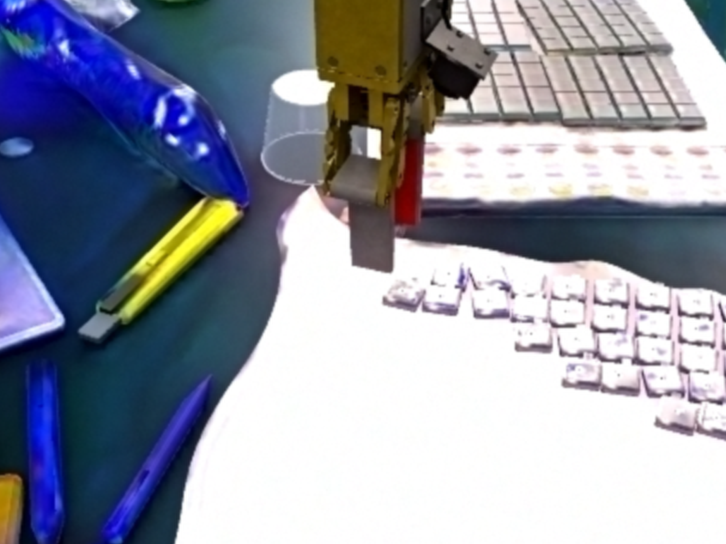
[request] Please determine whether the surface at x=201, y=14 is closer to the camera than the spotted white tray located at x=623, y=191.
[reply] nope
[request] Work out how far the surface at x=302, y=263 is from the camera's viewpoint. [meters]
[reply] 0.656 m
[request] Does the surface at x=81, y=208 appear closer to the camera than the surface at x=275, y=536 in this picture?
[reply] nope
